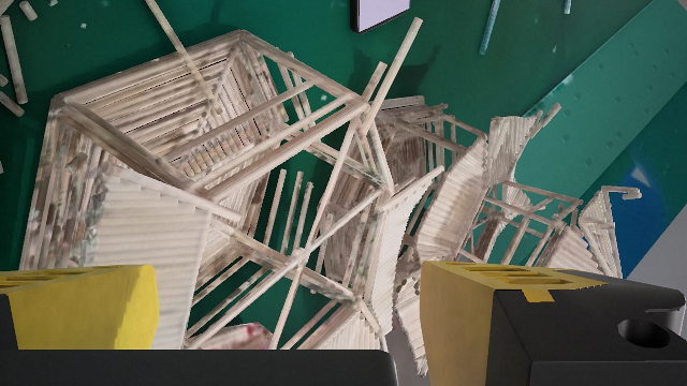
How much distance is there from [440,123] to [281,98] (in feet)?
1.011

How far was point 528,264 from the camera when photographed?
0.544 metres

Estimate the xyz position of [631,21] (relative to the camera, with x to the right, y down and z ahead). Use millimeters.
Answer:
(497, -295, 1150)

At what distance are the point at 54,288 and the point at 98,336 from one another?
20mm

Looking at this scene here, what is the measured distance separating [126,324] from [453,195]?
436 mm

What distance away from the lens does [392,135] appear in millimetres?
579

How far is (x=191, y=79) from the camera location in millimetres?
425

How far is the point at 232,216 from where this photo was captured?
33.1cm

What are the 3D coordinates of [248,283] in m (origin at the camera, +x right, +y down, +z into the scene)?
(-0.072, 0.069, 0.507)

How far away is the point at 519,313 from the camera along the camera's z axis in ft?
0.278

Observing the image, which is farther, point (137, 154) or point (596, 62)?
point (596, 62)

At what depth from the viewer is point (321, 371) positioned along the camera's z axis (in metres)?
0.066

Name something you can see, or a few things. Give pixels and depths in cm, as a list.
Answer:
- light blue glue stick (491,20): 72.5 cm
- wooden stick model (100,187): 27.6 cm

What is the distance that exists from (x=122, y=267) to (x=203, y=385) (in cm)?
8.1

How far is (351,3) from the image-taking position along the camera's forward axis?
528mm

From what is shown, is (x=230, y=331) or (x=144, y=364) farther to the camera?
(x=230, y=331)

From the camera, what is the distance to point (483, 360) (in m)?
0.097

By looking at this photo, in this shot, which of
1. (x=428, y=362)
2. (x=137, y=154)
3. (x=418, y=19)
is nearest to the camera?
(x=428, y=362)
